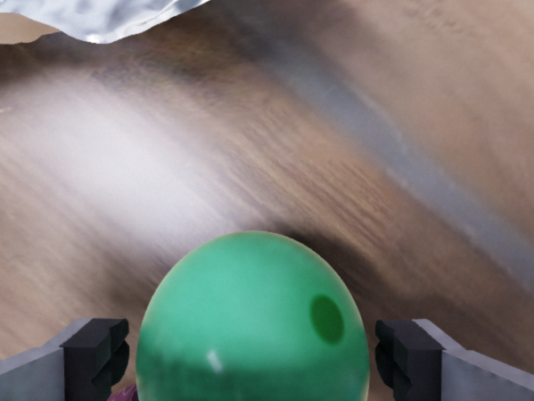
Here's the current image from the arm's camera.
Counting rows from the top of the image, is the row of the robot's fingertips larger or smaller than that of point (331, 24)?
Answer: The row number is larger for the robot's fingertips.
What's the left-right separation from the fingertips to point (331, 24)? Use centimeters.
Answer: Around 3.6 centimeters right.
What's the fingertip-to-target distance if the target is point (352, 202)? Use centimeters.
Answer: It measures 7.2 centimeters.
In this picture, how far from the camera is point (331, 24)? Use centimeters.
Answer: About 12.0 centimeters.
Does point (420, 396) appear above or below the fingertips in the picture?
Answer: Point (420, 396) appears below the fingertips in the picture.
